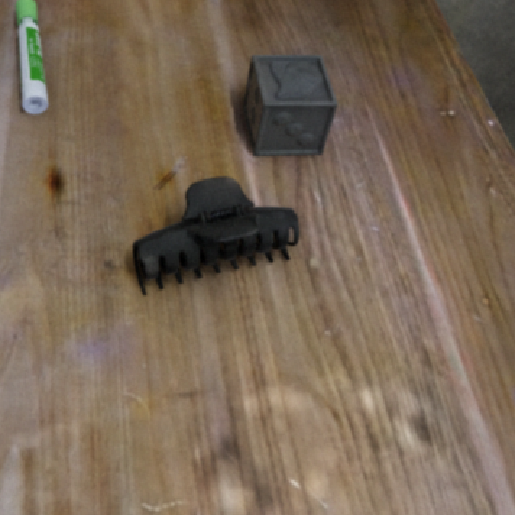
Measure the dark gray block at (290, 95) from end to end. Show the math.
Real size ≈ 7.4 cm
Opposite edges: (290, 54), (290, 155)
Size in pixels = 155 - 54 = 101 px
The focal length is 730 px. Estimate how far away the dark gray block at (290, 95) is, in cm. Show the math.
Distance from the camera = focal length × real size / size in pixels = 730 × 7.4 / 101 = 53.5 cm
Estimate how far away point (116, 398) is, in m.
0.40
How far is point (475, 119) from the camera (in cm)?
60.0
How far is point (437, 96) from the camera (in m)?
0.61
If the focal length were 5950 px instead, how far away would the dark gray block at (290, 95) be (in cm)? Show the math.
Distance from the camera = focal length × real size / size in pixels = 5950 × 7.4 / 101 = 435.9 cm
